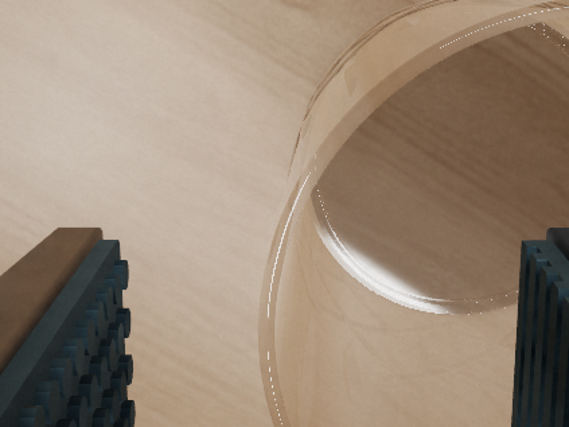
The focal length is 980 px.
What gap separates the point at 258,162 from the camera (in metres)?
0.209

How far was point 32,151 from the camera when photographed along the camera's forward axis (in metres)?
0.210

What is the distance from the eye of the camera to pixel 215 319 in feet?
0.718

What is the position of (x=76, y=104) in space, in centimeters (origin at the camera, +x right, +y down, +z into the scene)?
(-4.4, -2.3, 20.7)

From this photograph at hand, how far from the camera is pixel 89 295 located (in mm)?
88

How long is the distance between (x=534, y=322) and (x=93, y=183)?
13.5cm

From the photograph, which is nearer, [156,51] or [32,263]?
[32,263]

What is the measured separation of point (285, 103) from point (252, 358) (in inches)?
2.30

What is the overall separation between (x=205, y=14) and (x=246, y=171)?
0.112 ft

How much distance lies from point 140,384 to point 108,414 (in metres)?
0.134

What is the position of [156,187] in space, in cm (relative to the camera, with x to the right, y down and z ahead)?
(-2.8, -0.6, 21.1)

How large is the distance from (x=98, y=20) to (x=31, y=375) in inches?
5.67

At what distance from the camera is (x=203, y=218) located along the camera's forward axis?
0.213 meters

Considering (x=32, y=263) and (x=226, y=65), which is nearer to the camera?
(x=32, y=263)

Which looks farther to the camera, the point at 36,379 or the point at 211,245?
the point at 211,245

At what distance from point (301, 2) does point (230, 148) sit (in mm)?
34

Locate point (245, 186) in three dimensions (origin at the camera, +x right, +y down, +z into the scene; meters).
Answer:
(-0.008, -0.006, 0.211)

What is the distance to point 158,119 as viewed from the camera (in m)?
0.208

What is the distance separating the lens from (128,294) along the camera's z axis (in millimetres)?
218

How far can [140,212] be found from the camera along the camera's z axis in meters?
0.213

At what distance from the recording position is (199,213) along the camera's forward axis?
0.213m
